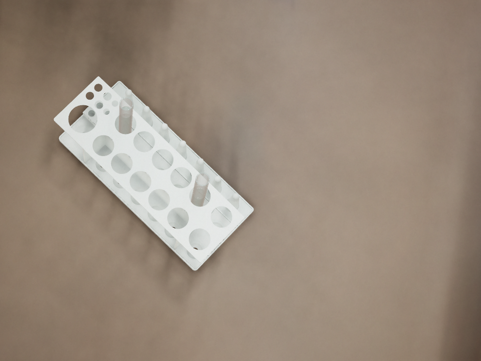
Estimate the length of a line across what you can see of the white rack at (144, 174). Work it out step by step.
Real size ~ 22.6 cm
Edge pixels: (76, 97), (225, 240)
Size in the image = sqrt((225 - 76)**2 + (240 - 97)**2) = 207 px
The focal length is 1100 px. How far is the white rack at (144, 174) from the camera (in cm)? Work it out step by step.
Depth = focal length * real size / size in the image = 1100 * 22.6 / 207 = 120.1 cm
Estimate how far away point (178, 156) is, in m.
1.202
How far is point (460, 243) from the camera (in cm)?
131.5
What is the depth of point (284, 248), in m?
1.294
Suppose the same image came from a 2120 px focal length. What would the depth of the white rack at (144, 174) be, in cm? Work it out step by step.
Depth = focal length * real size / size in the image = 2120 * 22.6 / 207 = 231.5 cm
